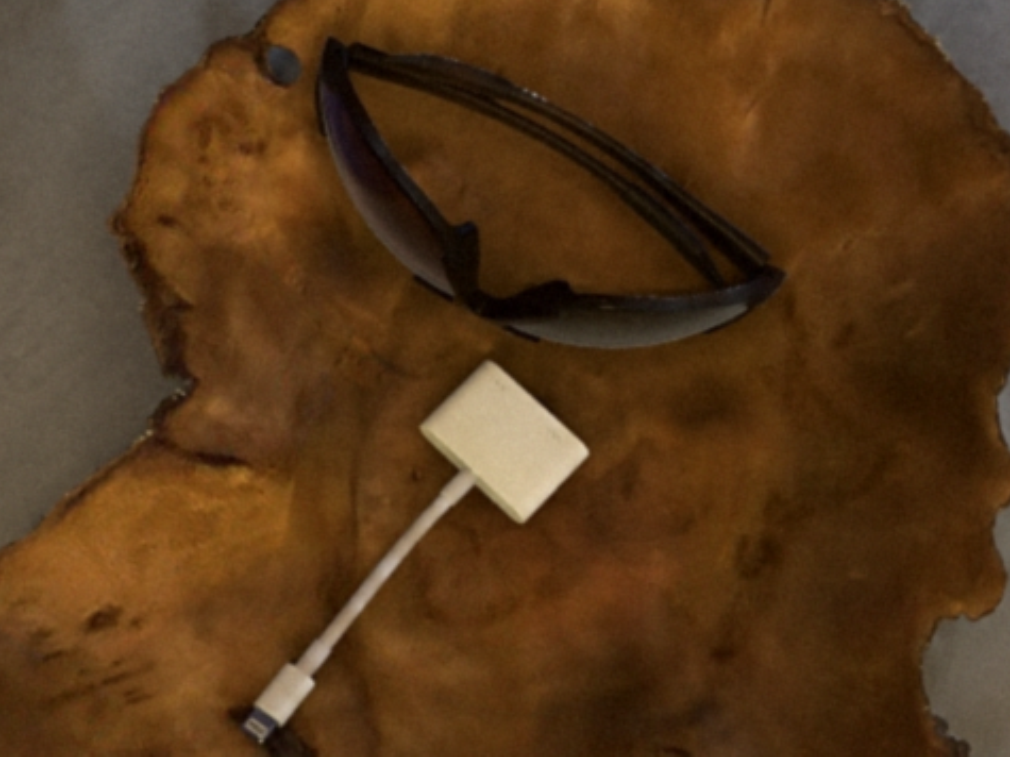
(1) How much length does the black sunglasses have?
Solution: 12.2 cm
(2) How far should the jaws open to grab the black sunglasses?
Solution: 5.9 cm
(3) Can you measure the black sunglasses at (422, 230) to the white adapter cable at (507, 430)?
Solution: 6.0 cm
